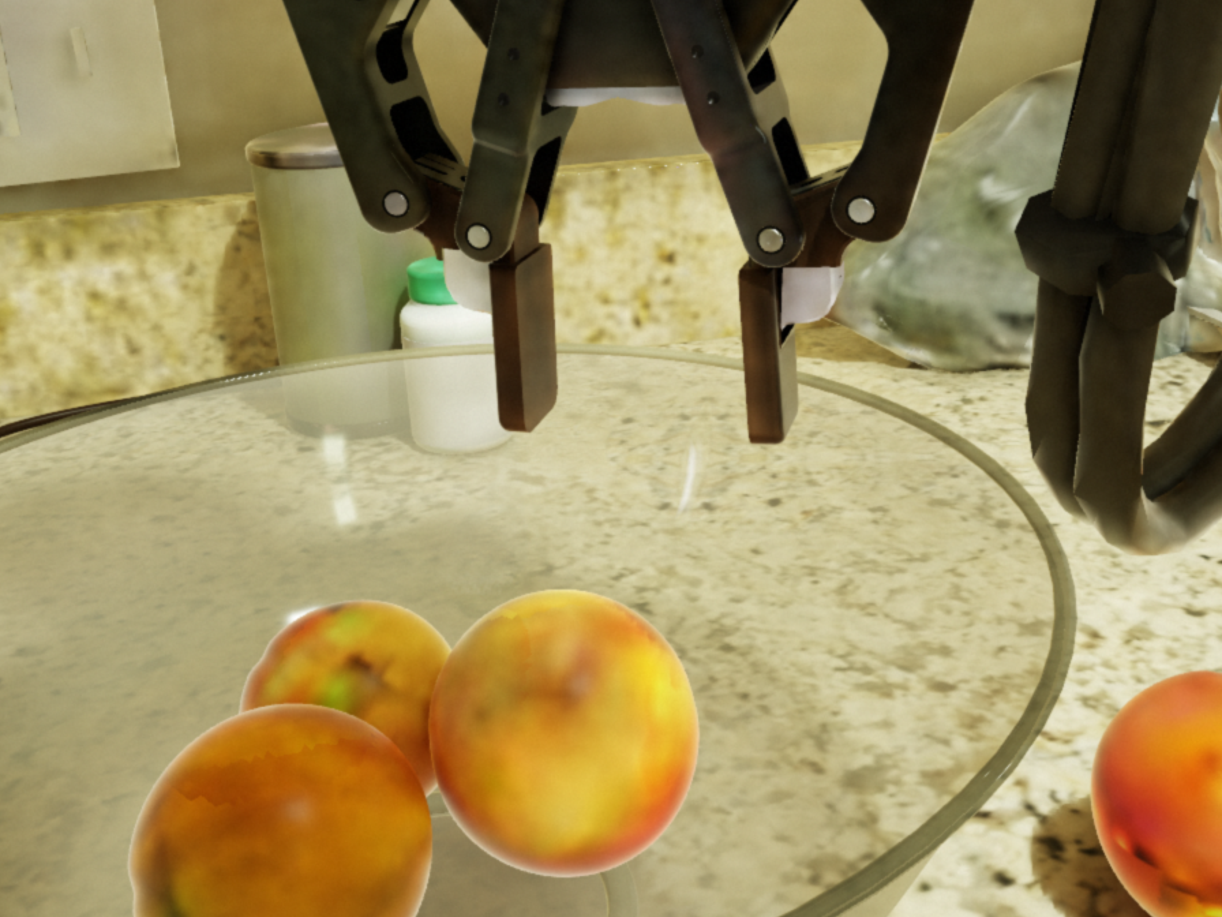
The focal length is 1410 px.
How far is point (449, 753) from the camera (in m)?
0.319
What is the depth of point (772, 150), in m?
0.269
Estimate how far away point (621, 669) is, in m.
0.320
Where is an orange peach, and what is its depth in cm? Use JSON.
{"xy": [303, 838], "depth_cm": 27.9}
